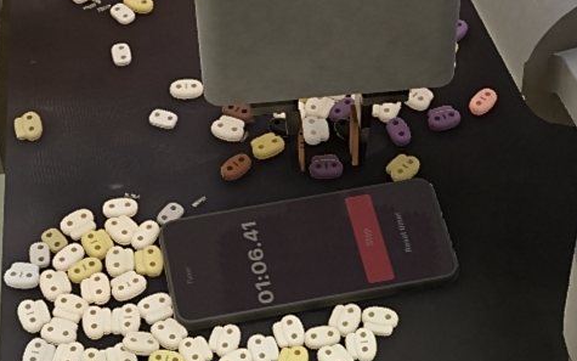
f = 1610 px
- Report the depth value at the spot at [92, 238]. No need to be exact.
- approximately 93 cm
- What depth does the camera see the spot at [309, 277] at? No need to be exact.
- approximately 90 cm
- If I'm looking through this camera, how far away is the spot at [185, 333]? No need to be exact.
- approximately 88 cm
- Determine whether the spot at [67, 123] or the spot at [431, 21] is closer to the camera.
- the spot at [431, 21]
